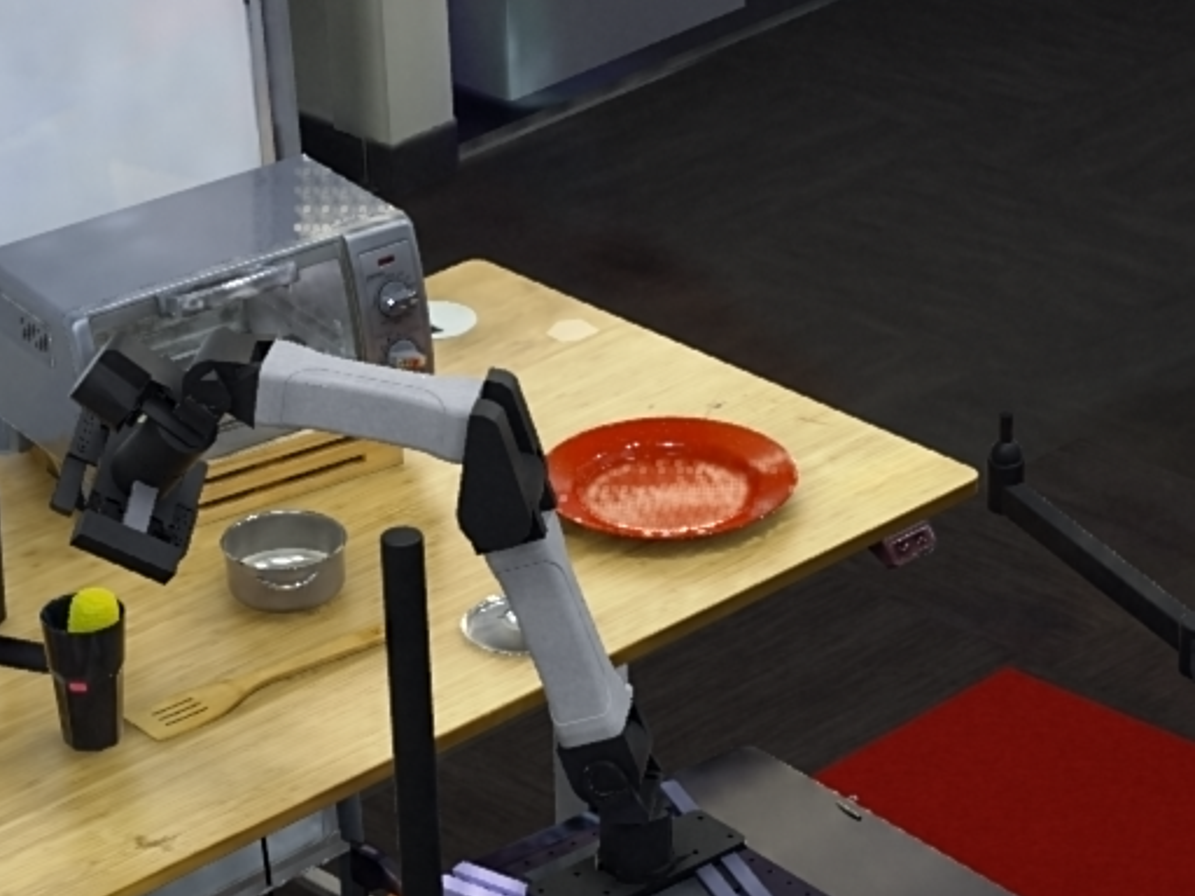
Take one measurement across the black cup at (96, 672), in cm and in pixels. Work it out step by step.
Actual size ≈ 6.4 cm
Opposite edges: (51, 672), (123, 672)
Apparent size = 123 - 51 = 72 px
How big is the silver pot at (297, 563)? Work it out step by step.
Actual size ≈ 11.4 cm
Opposite edges: (224, 561), (344, 561)
Apparent size = 344 - 224 = 120 px
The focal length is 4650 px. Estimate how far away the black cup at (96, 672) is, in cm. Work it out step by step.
Depth = focal length × actual size / apparent size = 4650 × 6.4 / 72 = 413.3 cm
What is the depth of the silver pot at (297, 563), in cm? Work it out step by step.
Depth = focal length × actual size / apparent size = 4650 × 11.4 / 120 = 441.8 cm
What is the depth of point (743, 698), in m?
5.877
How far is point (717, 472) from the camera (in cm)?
459.0
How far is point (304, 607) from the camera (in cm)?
437.8
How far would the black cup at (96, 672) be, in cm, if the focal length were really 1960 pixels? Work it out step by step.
Depth = focal length × actual size / apparent size = 1960 × 6.4 / 72 = 174.2 cm
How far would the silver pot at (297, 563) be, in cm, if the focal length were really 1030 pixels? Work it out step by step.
Depth = focal length × actual size / apparent size = 1030 × 11.4 / 120 = 97.8 cm
